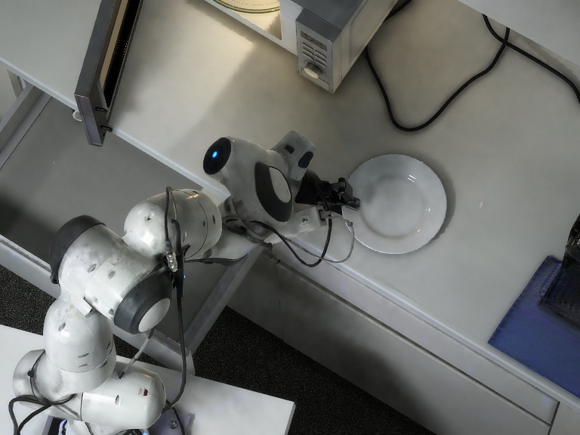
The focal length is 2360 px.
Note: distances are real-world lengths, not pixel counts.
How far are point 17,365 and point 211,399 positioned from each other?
483 millimetres

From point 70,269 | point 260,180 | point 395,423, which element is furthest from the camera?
point 395,423

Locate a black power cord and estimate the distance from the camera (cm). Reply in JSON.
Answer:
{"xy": [411, 129], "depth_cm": 428.6}

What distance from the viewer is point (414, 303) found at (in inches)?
164.99

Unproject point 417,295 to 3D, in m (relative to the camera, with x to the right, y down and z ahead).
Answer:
(0.226, 0.139, 4.196)

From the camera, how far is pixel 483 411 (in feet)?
14.860

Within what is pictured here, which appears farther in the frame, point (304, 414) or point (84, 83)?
point (304, 414)

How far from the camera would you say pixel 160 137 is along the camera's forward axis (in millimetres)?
4307

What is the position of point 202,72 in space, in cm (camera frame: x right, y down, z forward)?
(-16.1, -26.8, 434.7)

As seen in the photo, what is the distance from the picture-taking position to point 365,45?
4.328 m

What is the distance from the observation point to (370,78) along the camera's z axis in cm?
433.5

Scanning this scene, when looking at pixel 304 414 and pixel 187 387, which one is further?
pixel 304 414

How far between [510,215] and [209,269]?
587mm

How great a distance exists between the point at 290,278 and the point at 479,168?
0.462 metres

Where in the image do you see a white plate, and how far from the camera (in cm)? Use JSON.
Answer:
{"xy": [399, 180], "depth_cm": 426.2}

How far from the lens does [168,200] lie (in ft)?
11.981

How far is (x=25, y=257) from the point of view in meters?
4.302

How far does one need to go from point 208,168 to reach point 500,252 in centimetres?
58.3

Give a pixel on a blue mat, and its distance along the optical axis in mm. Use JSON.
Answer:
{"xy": [522, 342], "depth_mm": 4157}

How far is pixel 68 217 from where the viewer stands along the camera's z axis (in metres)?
4.470
